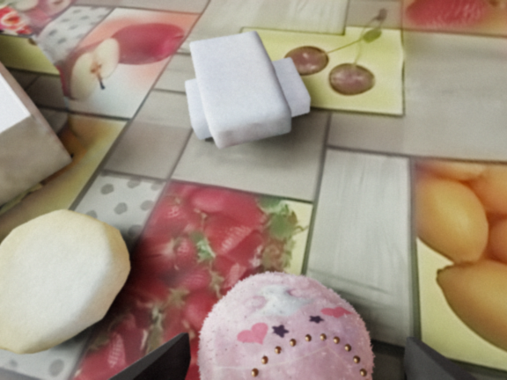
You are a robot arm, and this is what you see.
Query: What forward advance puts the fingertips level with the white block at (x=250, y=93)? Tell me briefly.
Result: 8.2cm along the approach axis.
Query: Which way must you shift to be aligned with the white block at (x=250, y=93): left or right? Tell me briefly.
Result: Left.
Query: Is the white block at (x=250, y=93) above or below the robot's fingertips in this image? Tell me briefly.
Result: The white block at (x=250, y=93) appears above the robot's fingertips in the image.
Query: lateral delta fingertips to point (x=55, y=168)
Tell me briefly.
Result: Around 17.5cm left.
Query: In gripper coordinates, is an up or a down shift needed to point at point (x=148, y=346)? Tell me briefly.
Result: It's down.
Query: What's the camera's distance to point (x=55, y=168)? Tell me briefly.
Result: I'd estimate 18.0cm.
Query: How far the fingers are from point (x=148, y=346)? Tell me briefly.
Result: 8.3cm, roughly.
